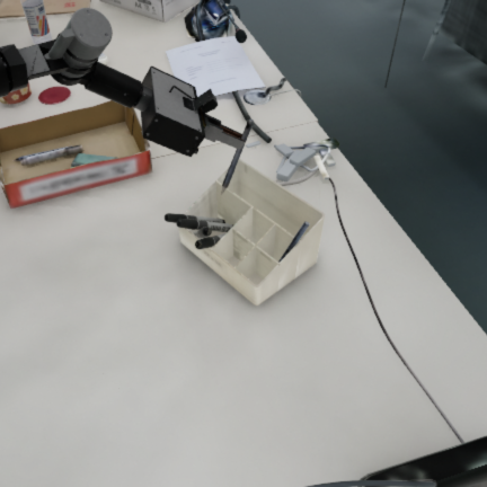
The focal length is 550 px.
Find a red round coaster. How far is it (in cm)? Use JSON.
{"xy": [47, 99], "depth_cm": 151.8}
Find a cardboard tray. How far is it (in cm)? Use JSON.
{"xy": [93, 132], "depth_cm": 139.0}
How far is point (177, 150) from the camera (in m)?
0.83
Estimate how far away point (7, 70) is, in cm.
69.0
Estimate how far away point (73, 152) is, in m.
1.32
